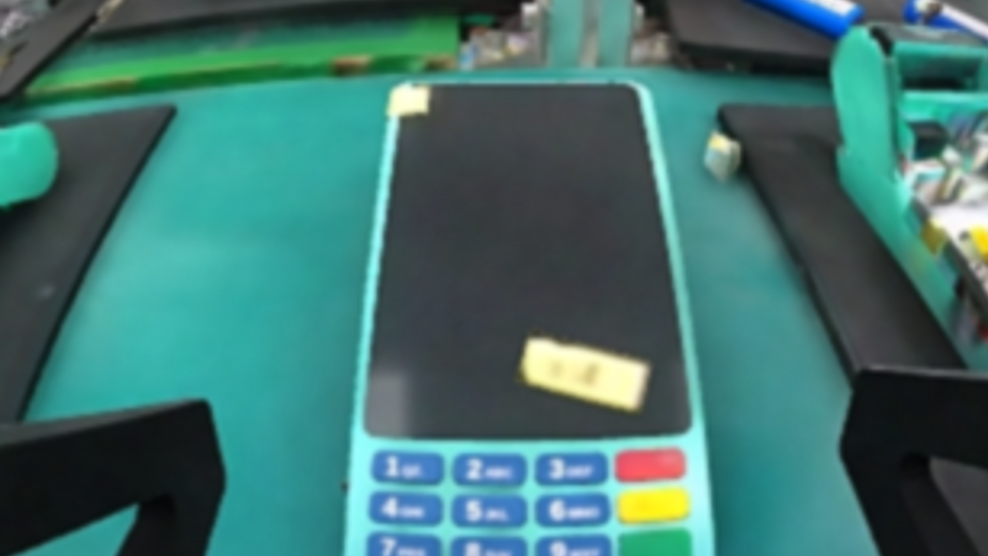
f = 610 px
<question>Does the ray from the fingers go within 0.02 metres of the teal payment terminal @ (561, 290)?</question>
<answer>yep</answer>
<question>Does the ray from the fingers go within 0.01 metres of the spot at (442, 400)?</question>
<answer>nope</answer>
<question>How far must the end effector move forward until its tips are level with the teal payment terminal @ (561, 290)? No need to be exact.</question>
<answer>0.06 metres</answer>
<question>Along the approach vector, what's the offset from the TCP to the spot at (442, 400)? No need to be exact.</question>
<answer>0.04 metres</answer>
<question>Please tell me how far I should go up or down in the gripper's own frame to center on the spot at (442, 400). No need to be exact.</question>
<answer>0.02 metres down</answer>
